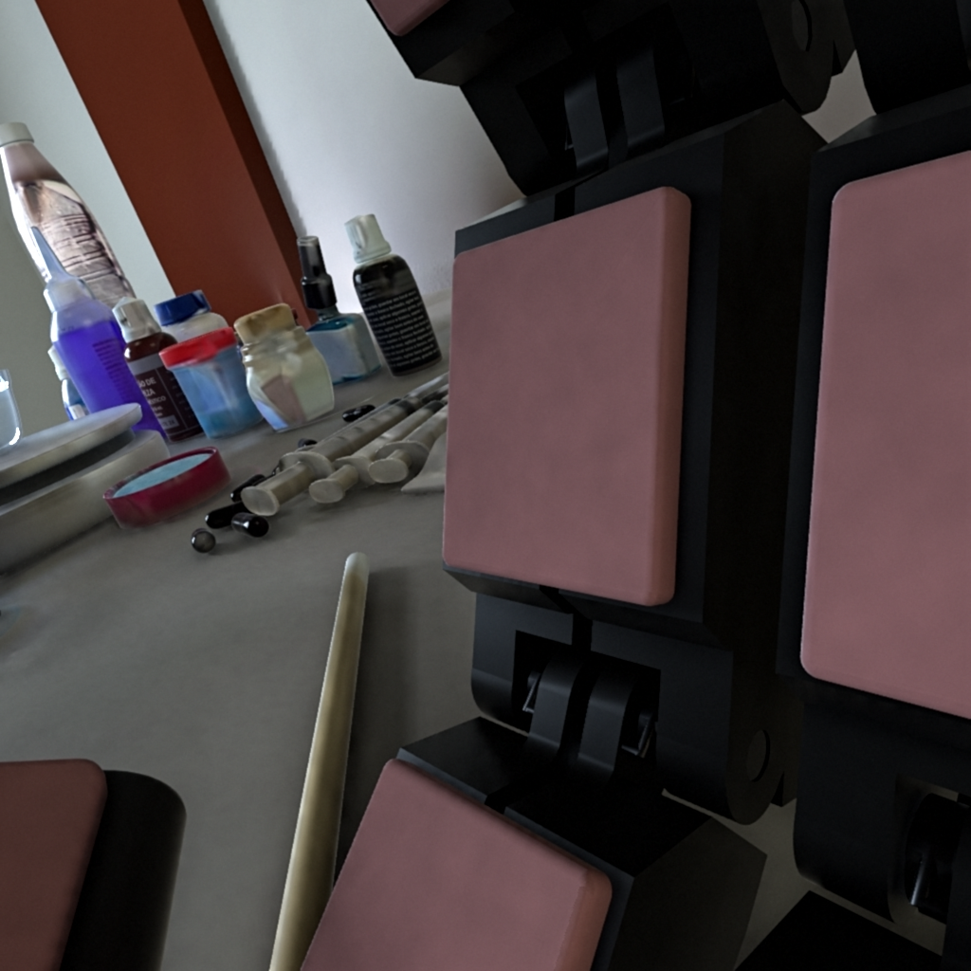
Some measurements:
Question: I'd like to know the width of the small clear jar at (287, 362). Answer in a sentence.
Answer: A gripper closing on the small clear jar at (287, 362) needs an opening of about 1.7 inches.

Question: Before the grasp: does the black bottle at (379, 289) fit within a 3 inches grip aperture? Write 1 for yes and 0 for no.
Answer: 1

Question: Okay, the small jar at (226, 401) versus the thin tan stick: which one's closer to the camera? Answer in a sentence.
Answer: Between the small jar at (226, 401) and the thin tan stick, the one closer to the camera is the thin tan stick.

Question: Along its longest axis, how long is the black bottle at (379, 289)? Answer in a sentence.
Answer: The overall length of the black bottle at (379, 289) works out to 2.7 inches.

